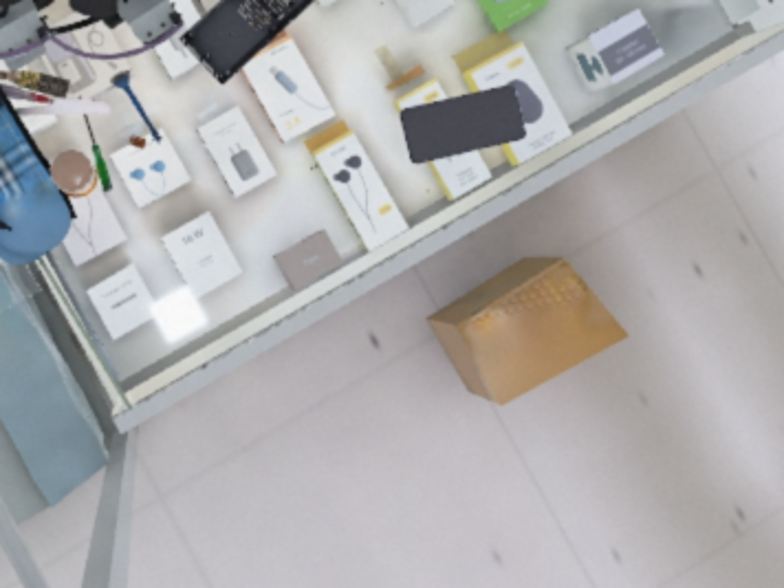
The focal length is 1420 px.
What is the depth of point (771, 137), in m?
2.717
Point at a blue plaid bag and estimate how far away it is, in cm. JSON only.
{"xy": [16, 179], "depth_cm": 177.8}
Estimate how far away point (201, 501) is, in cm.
252.4
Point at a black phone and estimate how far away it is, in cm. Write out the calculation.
Position in the image: (496, 126)
Opposite edges: (405, 137), (521, 110)
Size in the image = √((521 - 405)² + (137 - 110)²) = 119 px
Real size ≈ 16.3 cm
Distance = focal length × real size / size in the image = 1420 × 16.3 / 119 = 194.5 cm
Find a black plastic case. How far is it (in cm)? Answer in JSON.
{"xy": [230, 23], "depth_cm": 188.1}
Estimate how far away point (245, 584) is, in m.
2.516
